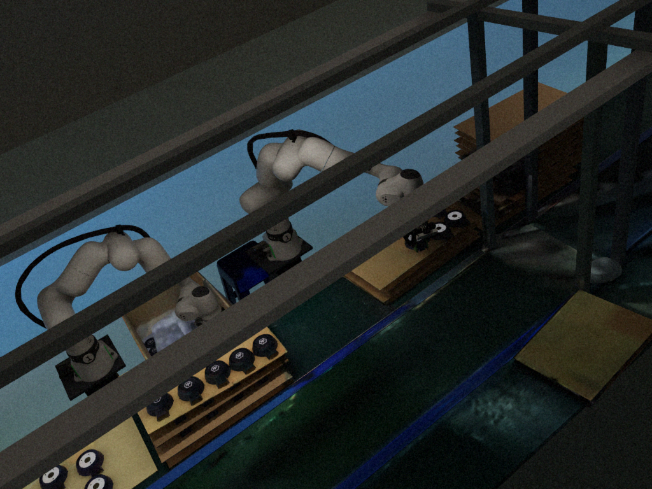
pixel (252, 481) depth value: 6.2 feet
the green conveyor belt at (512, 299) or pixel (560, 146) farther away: pixel (560, 146)
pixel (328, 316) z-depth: 7.8 feet
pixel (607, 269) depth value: 7.1 feet
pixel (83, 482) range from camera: 6.6 feet
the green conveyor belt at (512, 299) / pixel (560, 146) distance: 2.6 feet
